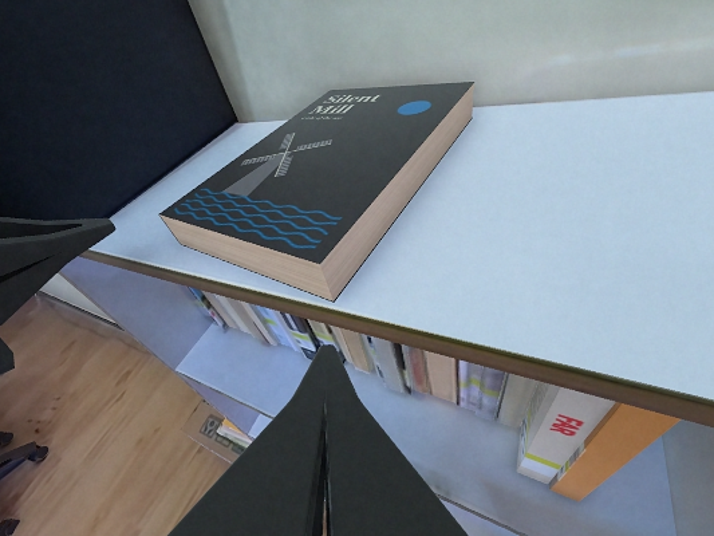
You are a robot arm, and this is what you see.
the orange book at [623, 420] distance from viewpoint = 20.6 centimetres
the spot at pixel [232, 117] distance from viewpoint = 38.4 centimetres
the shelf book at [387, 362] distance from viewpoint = 37.1 centimetres
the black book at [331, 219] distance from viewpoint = 16.2 centimetres
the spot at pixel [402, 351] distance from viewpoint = 34.2 centimetres
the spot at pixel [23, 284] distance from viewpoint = 15.2 centimetres
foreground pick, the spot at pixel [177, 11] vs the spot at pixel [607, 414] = the spot at pixel [607, 414]
